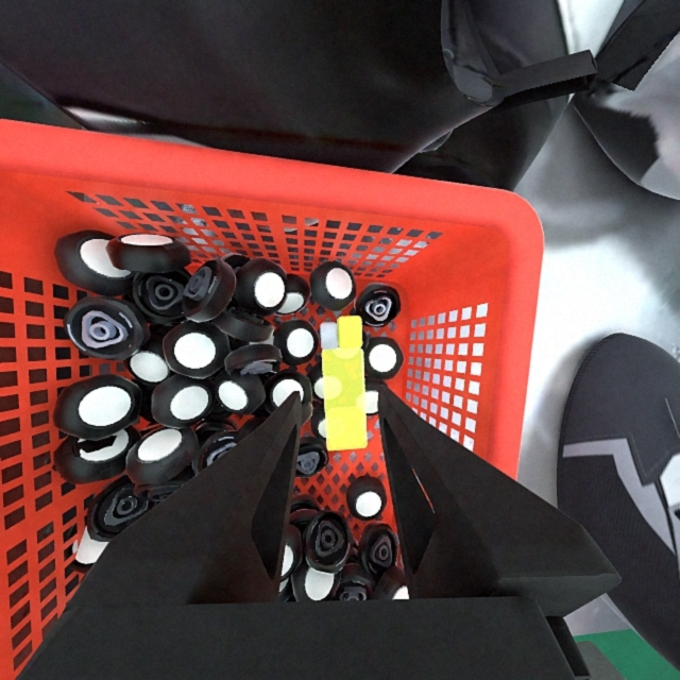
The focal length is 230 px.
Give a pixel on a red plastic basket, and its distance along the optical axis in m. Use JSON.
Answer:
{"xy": [489, 221], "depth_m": 0.095}

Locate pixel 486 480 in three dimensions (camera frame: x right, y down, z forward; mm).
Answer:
(31, 30, 49)

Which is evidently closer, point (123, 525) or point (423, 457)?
point (423, 457)

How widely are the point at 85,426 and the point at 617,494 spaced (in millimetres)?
324

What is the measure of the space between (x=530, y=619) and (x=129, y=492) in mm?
181

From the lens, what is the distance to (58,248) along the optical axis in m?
0.098

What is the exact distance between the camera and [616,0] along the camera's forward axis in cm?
10.2

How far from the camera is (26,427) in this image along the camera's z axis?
0.313ft

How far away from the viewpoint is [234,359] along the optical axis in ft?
0.390

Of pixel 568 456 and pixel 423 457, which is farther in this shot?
pixel 568 456

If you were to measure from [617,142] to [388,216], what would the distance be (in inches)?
8.16

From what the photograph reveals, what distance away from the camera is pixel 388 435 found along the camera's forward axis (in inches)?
3.87

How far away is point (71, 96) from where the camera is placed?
7.1 cm

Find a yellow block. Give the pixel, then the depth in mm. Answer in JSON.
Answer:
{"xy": [342, 367], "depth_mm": 137}

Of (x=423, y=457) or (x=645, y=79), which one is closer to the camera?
(x=423, y=457)

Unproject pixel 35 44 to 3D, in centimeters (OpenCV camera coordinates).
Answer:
(-8.1, -7.9, 6.2)

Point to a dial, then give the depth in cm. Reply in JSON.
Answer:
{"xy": [171, 401], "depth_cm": 11.9}

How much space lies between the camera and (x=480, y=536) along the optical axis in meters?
0.038

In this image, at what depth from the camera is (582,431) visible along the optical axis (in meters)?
0.182

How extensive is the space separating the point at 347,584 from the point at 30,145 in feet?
0.825
